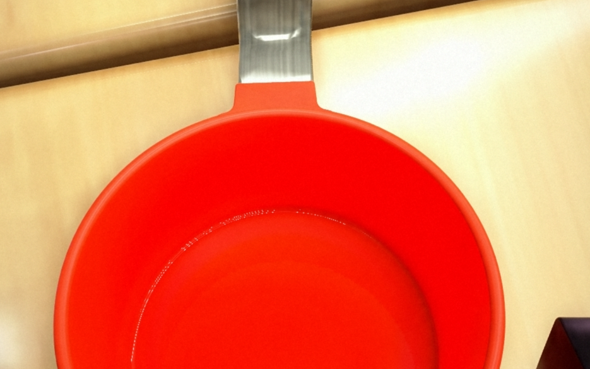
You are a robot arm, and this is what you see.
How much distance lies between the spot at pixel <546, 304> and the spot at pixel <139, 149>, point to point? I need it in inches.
Roughly 3.6 inches

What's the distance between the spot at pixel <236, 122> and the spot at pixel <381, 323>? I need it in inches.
Roughly 1.8 inches

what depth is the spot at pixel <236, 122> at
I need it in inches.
Roughly 3.9 inches

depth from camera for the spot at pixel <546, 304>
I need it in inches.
Roughly 4.8 inches

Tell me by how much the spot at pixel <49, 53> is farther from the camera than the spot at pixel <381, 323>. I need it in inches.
Roughly 1.0 inches

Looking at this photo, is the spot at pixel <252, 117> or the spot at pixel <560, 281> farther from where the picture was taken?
The spot at pixel <560, 281>

